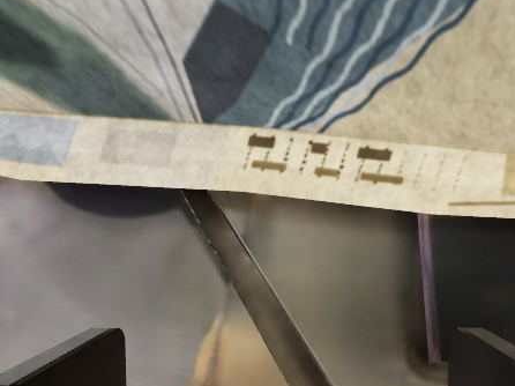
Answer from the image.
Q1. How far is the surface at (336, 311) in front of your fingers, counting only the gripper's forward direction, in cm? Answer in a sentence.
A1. That'd be 7.3 centimeters.

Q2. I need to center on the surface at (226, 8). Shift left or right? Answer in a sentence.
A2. That's left.

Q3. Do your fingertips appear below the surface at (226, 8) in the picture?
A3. Yes.

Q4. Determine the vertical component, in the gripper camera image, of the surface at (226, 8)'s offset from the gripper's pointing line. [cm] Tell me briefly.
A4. Target offset 10.3 centimeters up.

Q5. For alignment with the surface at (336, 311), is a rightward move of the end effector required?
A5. yes

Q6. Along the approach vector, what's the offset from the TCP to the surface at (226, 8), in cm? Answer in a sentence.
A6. The surface at (226, 8) is 1.6 centimeters ahead.

